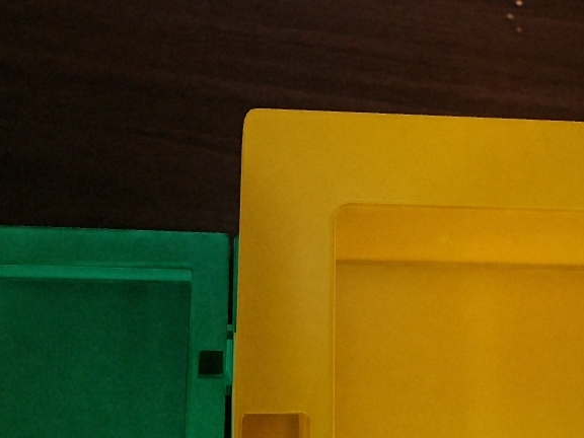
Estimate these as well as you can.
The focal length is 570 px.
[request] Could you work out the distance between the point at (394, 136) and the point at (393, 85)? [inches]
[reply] 8.0 inches.
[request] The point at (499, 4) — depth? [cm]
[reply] 26.7 centimetres.
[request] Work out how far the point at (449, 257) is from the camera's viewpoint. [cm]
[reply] 12.3 centimetres.
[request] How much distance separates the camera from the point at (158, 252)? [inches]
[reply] 5.9 inches.
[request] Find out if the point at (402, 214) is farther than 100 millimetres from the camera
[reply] No.
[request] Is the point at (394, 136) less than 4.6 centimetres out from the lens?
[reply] No.
